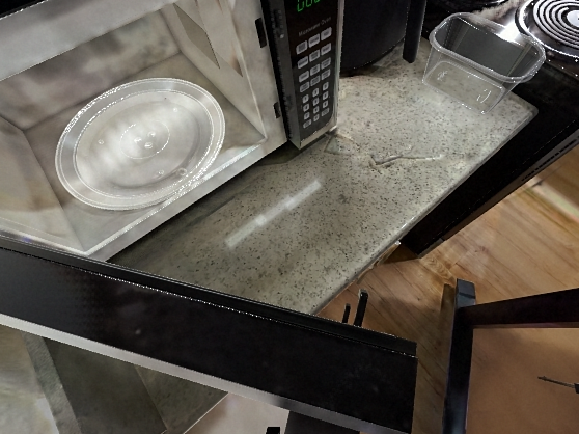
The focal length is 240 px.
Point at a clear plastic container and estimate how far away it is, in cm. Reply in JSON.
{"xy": [467, 43], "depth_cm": 49.9}
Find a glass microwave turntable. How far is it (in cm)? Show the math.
Position in the image: (169, 152)
Edges: (61, 183), (218, 104)
Size in the image = √((218 - 61)² + (183 - 104)²) = 176 px
Actual size ≈ 27.5 cm
Distance = focal length · actual size / size in the image = 240 · 27.5 / 176 = 37.5 cm
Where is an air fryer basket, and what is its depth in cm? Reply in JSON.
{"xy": [369, 18], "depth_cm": 43.8}
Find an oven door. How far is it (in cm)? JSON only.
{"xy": [529, 168], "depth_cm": 57.8}
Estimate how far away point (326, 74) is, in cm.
33.6
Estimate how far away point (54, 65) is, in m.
0.398
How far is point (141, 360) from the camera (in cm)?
9.3
